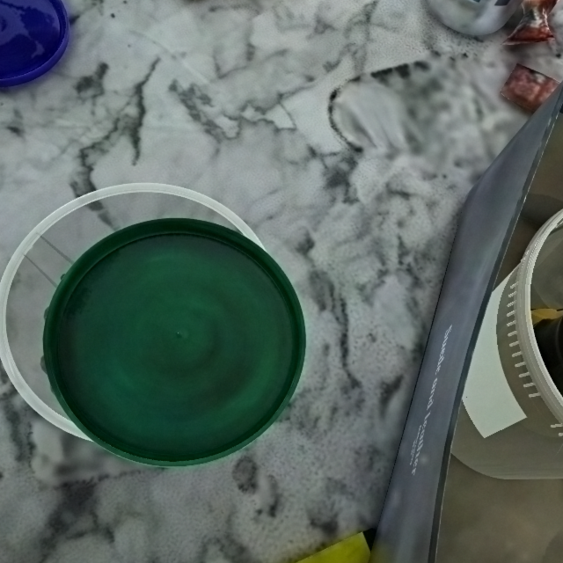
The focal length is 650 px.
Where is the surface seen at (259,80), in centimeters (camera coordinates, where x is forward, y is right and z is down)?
(42.4, -1.4, -12.9)

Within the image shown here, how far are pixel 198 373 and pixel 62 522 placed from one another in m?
0.146

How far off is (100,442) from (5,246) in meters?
0.192

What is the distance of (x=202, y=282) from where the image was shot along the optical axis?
0.232m

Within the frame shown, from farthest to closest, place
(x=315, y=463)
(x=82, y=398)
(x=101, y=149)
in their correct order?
(x=101, y=149), (x=315, y=463), (x=82, y=398)

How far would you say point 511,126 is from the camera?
1.451ft

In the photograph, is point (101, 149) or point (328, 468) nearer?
point (328, 468)

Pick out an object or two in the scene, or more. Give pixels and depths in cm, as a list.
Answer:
- green lid (219, 371): 22.1 cm
- twisted sweet (529, 29): 45.4 cm

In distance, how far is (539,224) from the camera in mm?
412

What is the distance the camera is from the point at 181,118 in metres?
0.404

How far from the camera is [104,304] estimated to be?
0.735ft

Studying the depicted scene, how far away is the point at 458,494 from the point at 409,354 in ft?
0.262

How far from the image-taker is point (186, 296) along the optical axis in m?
0.229

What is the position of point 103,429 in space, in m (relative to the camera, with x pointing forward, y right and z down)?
(0.210, -0.057, 0.048)

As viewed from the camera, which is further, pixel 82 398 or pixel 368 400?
pixel 368 400

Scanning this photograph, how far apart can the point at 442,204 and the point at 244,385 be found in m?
0.237

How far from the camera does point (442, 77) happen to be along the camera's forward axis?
448mm

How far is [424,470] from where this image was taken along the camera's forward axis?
26.4 centimetres
